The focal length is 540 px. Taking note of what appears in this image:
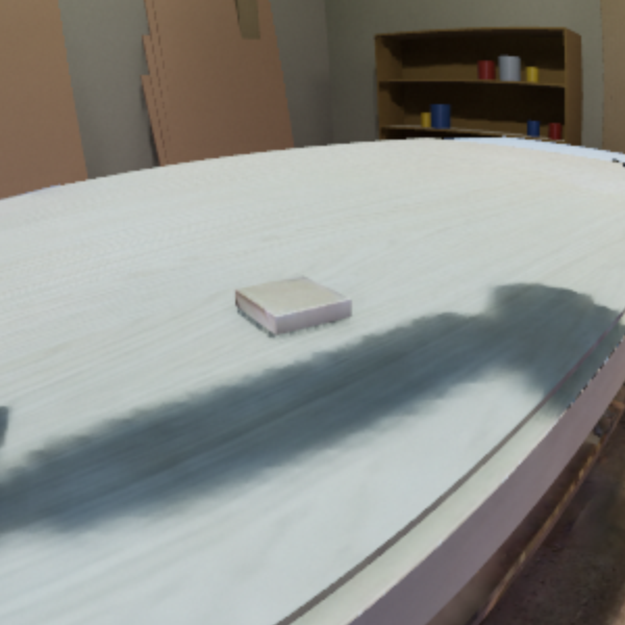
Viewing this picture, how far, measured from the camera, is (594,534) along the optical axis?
4.395ft

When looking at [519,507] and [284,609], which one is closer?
[284,609]

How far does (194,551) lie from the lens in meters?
0.13

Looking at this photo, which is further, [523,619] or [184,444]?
[523,619]

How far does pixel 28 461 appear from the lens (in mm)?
164

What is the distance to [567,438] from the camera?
224 mm

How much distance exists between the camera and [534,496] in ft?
0.69

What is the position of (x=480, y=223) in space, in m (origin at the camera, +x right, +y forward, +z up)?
(0.162, 0.502, 0.085)

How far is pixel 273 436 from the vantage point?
18.3 centimetres

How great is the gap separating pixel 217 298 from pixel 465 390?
0.523 ft

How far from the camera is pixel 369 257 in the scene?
390 millimetres

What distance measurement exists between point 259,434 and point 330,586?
7.1cm

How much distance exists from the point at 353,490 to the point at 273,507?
25 millimetres

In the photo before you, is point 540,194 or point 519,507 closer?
point 519,507

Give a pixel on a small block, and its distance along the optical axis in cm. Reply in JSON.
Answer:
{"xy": [319, 301], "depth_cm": 27.5}

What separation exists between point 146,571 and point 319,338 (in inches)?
6.03

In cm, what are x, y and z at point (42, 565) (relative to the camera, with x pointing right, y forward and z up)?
(-7.0, 12.1, -6.8)

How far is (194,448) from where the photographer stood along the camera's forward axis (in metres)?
0.17
